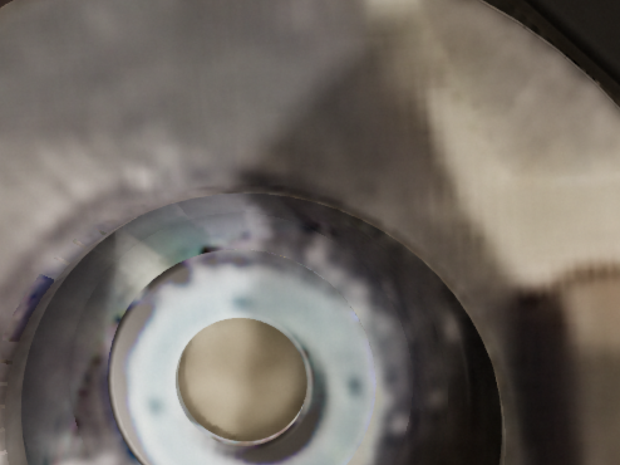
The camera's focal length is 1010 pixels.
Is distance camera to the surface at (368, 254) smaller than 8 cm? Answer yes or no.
No.
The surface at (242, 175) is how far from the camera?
About 10.6 cm.
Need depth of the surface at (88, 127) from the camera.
About 10.7 cm.
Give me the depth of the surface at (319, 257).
About 12.1 cm.
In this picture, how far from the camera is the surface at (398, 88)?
About 10.3 cm.
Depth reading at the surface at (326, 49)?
About 10.4 cm.
